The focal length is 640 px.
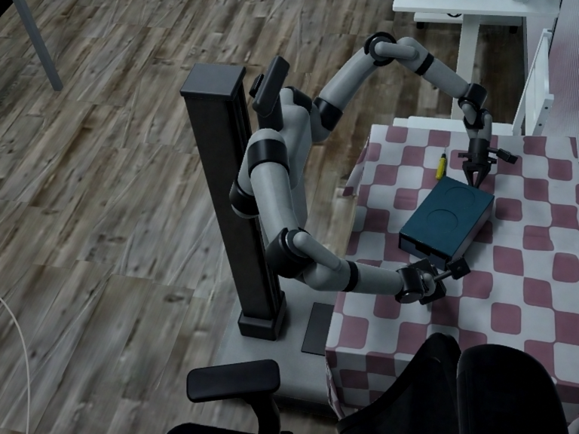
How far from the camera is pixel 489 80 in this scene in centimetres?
329.6

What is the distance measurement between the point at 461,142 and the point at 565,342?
70.3 centimetres

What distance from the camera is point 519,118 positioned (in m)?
2.364

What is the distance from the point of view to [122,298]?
2.607 metres

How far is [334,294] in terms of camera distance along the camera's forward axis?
2.276 m

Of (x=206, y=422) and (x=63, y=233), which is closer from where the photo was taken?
(x=206, y=422)

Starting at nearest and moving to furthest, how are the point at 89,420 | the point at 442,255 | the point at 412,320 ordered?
the point at 412,320 < the point at 442,255 < the point at 89,420

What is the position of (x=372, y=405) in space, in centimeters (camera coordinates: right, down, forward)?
(19.5, 44.3, 150.3)

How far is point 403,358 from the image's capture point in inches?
58.18

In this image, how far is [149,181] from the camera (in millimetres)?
3046

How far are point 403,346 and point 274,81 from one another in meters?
0.679

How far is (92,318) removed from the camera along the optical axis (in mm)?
2557

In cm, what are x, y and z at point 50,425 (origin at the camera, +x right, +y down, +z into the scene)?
(-84.8, 73.9, 227.2)

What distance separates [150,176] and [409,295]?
198.4cm

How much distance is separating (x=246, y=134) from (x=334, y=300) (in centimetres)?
86.3

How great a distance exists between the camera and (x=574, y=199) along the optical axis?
5.721ft

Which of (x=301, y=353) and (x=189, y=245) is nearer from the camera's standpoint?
(x=301, y=353)
